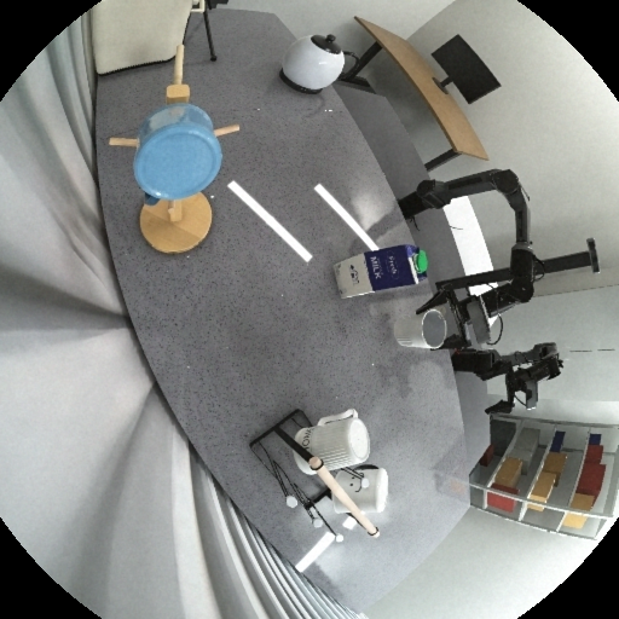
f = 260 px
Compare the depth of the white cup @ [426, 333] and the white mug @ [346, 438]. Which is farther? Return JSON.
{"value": "white cup"}
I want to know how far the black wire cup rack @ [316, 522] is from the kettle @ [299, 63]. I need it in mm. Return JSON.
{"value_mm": 985}
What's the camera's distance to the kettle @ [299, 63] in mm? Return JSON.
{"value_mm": 452}
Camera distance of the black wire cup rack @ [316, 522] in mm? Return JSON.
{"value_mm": 299}
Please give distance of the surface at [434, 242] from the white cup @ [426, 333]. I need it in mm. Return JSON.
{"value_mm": 467}
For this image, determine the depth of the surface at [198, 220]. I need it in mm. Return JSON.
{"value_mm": 407}
